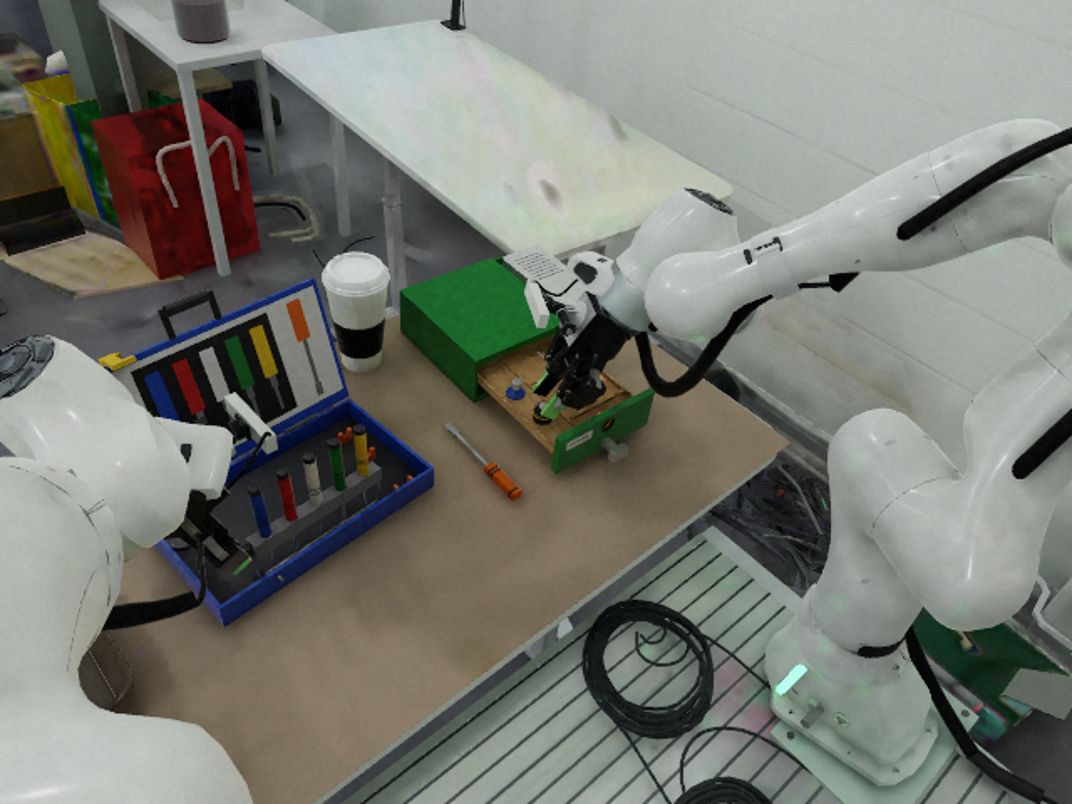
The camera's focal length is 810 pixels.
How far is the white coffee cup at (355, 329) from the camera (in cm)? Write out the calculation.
Real size ≈ 7.0 cm
Edges: (335, 329), (383, 329)
Size in pixels = 383 - 335 = 48 px
Depth = focal length · real size / size in pixels = 810 · 7.0 / 48 = 118.1 cm
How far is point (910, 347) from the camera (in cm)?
216.5
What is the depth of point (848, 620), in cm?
91.7
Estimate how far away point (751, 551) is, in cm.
219.5
